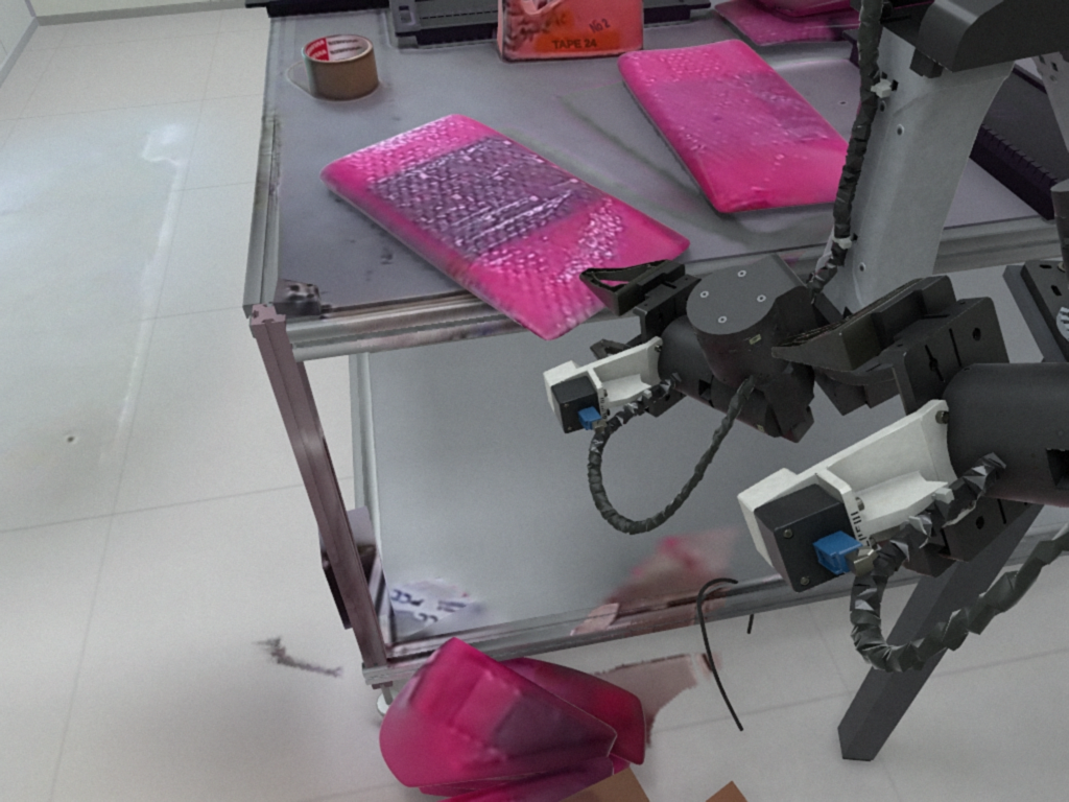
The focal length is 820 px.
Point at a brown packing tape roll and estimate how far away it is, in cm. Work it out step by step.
Pixel: (327, 59)
Endpoints: (306, 73), (375, 62)
Size in the image = √((375 - 306)² + (73 - 62)²) = 70 px
Real size ≈ 8.8 cm
Distance from the camera = focal length × real size / size in the image = 820 × 8.8 / 70 = 103.1 cm
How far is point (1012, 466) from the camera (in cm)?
31.8
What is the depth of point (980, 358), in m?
0.357
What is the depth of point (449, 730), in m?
1.146
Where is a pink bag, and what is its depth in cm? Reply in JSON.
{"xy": [456, 735], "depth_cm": 114.4}
